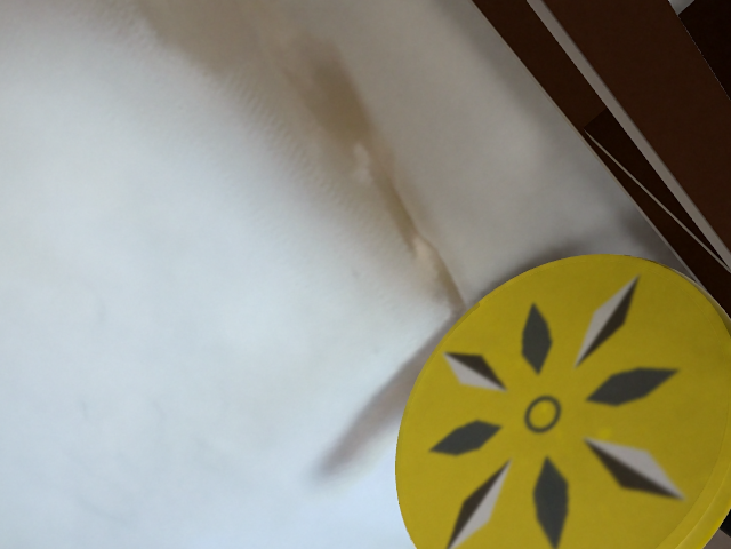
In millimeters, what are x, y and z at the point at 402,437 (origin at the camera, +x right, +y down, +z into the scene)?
(38, 167, 844)

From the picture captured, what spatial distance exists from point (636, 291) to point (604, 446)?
0.150 meters

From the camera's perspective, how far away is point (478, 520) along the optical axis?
2.391 ft

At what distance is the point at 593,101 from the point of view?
2.350 ft

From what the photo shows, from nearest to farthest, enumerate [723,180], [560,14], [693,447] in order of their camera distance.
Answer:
[560,14], [723,180], [693,447]

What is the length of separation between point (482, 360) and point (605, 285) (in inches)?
5.57

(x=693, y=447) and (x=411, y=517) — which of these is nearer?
(x=693, y=447)

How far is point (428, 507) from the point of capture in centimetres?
77.3

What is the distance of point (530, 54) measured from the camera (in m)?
0.676

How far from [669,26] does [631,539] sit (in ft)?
1.381

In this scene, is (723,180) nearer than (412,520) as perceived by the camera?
Yes

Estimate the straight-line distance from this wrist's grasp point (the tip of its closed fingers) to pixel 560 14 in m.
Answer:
0.272

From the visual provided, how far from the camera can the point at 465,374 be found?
0.833 metres

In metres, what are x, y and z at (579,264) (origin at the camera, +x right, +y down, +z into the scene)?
(0.209, -0.009, 0.811)

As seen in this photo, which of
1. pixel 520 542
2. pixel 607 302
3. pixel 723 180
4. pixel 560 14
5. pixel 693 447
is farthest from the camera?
pixel 607 302

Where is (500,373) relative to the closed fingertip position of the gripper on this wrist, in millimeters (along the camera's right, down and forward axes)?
(135, 98, 709)

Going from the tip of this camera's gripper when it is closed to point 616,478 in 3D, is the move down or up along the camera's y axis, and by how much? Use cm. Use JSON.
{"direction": "down", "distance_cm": 16.5}

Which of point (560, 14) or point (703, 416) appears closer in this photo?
point (560, 14)

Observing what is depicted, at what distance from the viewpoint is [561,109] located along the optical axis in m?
0.714

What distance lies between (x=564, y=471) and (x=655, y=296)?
0.571 ft

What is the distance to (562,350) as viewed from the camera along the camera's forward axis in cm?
76.9

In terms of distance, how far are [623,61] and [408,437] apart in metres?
0.553

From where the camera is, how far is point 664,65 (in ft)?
1.176

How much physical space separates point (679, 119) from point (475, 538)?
459 millimetres

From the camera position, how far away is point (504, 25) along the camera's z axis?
65.6cm

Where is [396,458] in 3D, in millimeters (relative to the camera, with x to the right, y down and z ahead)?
(32, 186, 835)
